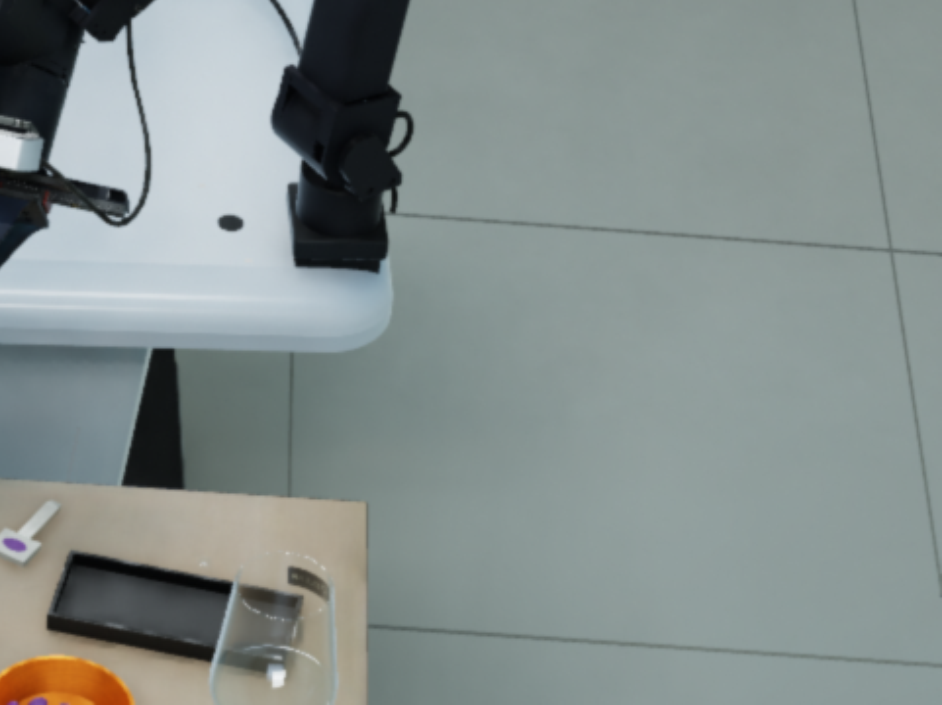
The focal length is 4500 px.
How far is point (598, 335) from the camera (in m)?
4.36
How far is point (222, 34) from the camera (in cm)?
342.3
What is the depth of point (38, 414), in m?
3.42
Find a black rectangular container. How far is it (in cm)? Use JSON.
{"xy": [96, 584], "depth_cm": 292.8}
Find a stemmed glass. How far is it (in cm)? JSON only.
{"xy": [275, 647], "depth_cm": 260.8}
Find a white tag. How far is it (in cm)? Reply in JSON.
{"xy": [8, 541], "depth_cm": 295.2}
